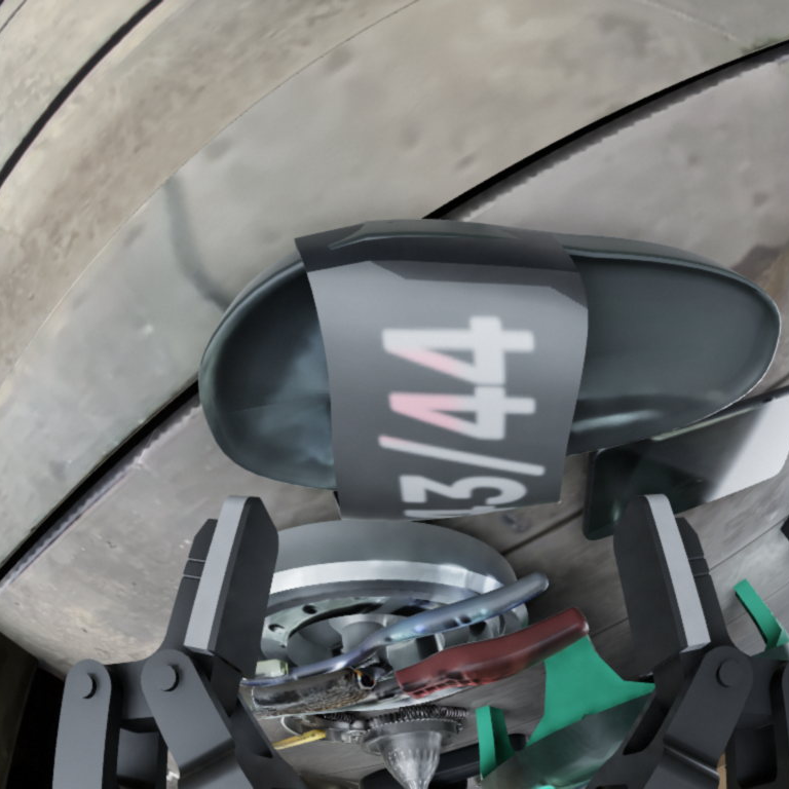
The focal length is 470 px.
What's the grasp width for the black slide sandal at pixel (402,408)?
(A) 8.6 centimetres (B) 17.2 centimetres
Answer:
(A)
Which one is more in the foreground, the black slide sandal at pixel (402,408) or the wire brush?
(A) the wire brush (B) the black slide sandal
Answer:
(B)
